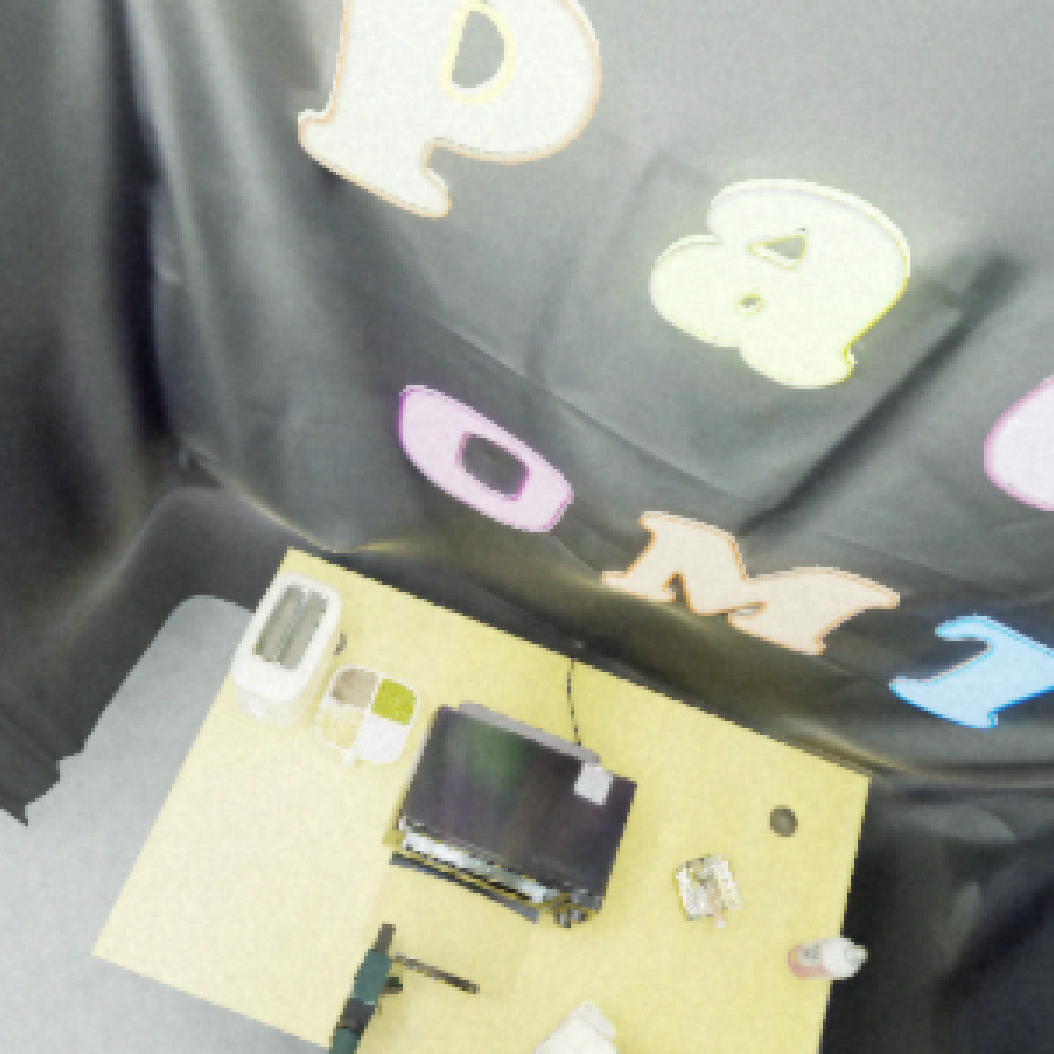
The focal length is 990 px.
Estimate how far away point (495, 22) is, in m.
0.866
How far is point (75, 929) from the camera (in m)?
2.287
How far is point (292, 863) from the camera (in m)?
1.689
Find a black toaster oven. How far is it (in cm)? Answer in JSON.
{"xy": [470, 933], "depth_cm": 165.0}
